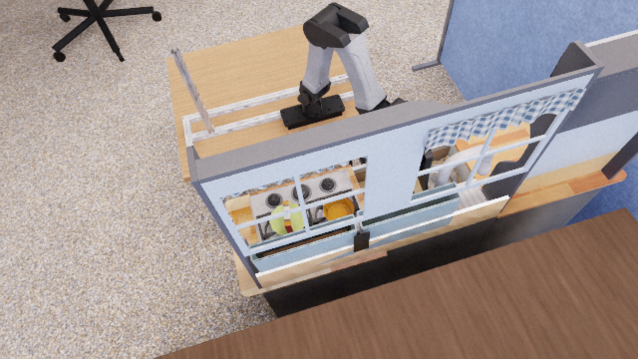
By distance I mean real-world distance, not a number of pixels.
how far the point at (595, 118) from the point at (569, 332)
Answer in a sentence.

The actual distance between the point at (595, 118) and the point at (569, 332) is close to 1.4 feet.

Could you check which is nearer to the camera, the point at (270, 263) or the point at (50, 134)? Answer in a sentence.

Comparing the point at (270, 263) with the point at (50, 134), the nearer to the camera is the point at (270, 263).

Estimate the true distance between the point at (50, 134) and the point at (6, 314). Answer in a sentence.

As the crow flies, the point at (50, 134) to the point at (6, 314) is 3.0 feet.

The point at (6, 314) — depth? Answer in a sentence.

The camera's distance to the point at (6, 314) comes out to 5.2 feet.

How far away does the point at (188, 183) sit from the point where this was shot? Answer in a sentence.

The depth of the point at (188, 183) is 6.1 feet.

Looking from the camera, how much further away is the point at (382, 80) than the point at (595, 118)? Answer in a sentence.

The offset in depth of the point at (382, 80) relative to the point at (595, 118) is 4.3 feet.

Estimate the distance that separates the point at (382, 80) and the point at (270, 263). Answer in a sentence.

Going straight from the point at (382, 80) to the point at (270, 263) covers 4.7 feet.

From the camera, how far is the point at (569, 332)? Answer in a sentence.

Relative to the camera, the point at (569, 332) sits at a depth of 2.6 feet.

